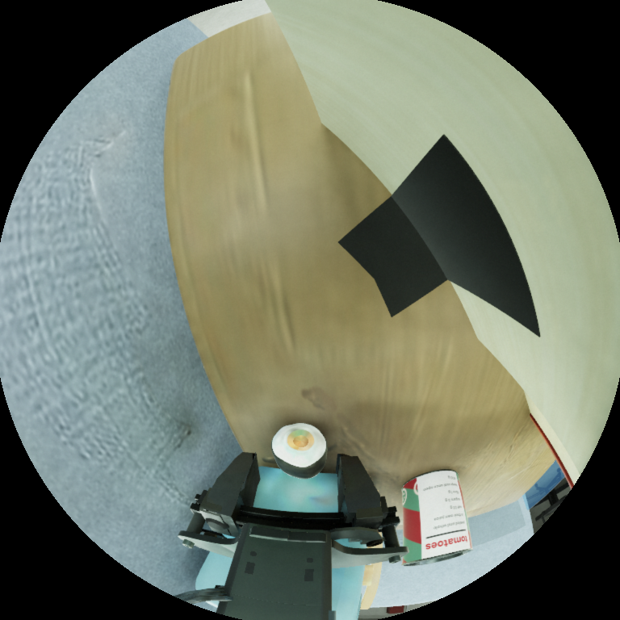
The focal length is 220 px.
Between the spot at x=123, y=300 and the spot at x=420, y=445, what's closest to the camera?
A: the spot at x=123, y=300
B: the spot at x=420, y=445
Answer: A
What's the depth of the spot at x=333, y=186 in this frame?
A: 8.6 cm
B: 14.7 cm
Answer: A
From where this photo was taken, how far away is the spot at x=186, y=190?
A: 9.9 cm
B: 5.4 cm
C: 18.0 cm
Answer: A
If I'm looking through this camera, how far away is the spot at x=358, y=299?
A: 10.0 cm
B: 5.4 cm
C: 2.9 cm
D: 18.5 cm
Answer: A
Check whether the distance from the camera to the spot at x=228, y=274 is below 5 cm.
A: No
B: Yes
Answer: A
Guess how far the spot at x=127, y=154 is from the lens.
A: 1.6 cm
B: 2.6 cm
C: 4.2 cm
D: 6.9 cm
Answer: D
